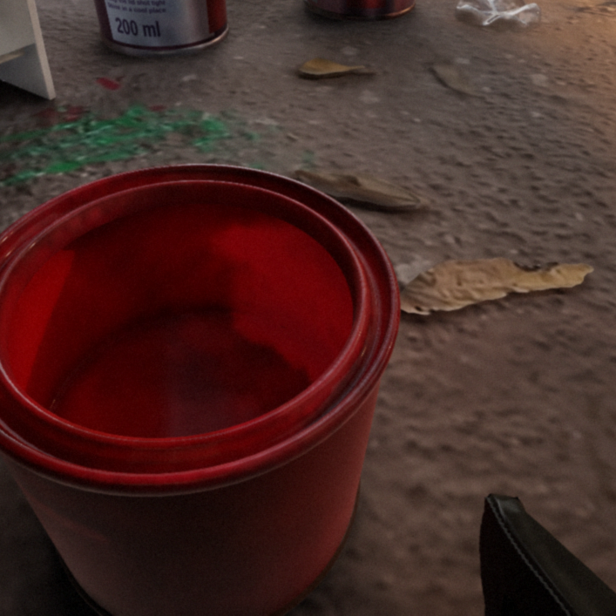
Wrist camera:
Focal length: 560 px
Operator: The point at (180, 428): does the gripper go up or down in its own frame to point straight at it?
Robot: Down.
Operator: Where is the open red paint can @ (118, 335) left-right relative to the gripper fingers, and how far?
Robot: 3.6 centimeters to the left.
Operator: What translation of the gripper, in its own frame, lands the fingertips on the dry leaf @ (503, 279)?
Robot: 8.7 centimeters to the right, 1.1 centimeters down and 11.7 centimeters forward.
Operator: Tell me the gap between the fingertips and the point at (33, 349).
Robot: 6.1 centimeters.
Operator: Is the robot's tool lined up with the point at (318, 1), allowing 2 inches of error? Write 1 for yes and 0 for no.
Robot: 0
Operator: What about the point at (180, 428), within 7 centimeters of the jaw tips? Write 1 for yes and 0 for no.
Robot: 1
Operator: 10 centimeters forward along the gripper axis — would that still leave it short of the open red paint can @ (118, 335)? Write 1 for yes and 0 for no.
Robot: 0
